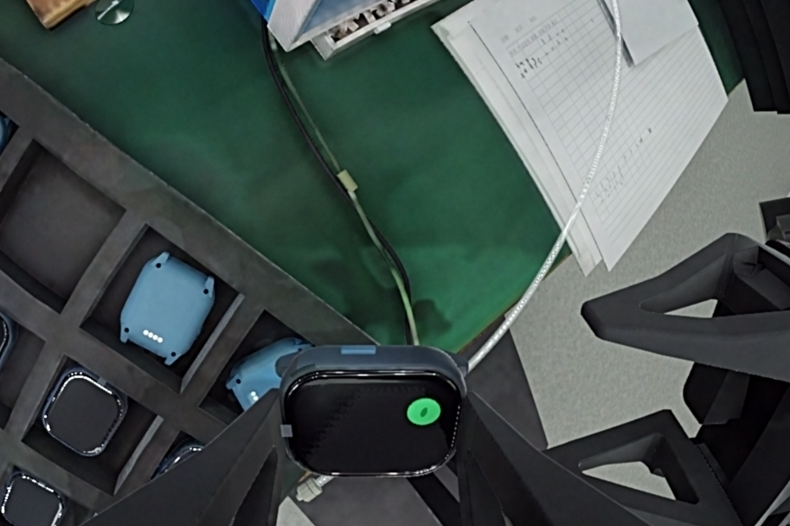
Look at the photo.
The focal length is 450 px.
Seen from the wrist camera, the white record papers at pixel x=498, y=86 is offset from the fingertips by 8.0 centimetres to the right.
Projected onto the approach axis, the distance from the fingertips to the white record papers at pixel x=498, y=86 comes to 20.9 centimetres.
